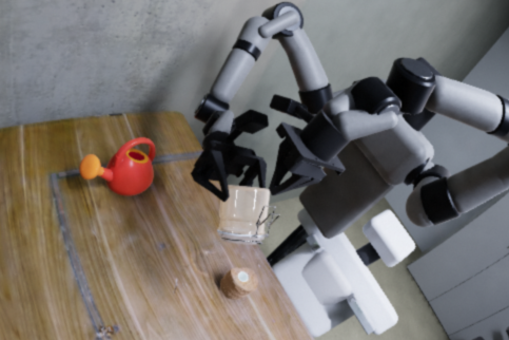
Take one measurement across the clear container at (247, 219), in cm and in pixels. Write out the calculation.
Physical size ≈ 9.0 cm
Endpoints: (245, 244), (252, 186)
Size in the image = √((252 - 245)² + (244 - 186)²) = 58 px
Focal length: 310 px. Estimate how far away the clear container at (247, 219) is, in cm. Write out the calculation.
Depth = focal length × physical size / size in the image = 310 × 9.0 / 58 = 48.1 cm
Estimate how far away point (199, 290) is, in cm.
69.5
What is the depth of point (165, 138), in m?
0.932
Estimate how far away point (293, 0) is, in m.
0.854
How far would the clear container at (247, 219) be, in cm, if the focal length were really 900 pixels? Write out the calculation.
Depth = focal length × physical size / size in the image = 900 × 9.0 / 58 = 139.7 cm
